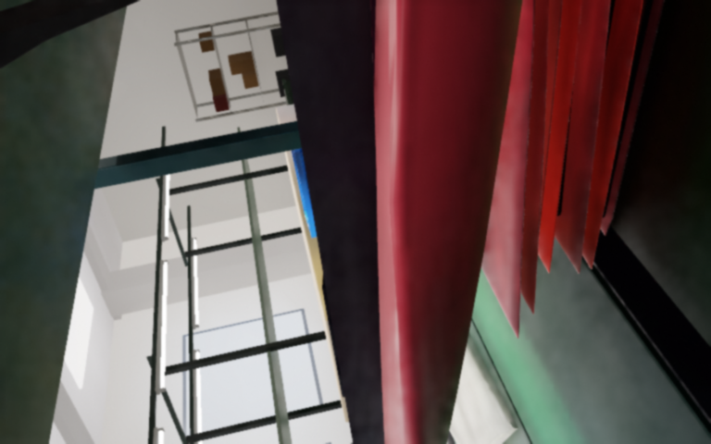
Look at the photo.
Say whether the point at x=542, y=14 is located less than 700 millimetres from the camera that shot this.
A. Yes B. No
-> A
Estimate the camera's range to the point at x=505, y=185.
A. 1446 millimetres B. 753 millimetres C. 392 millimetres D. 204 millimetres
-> C
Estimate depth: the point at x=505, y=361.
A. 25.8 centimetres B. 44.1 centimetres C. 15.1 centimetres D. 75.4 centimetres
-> D
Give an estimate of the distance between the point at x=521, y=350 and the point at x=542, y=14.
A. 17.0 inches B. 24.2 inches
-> A
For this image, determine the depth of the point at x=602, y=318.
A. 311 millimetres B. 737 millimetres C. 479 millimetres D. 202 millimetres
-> C
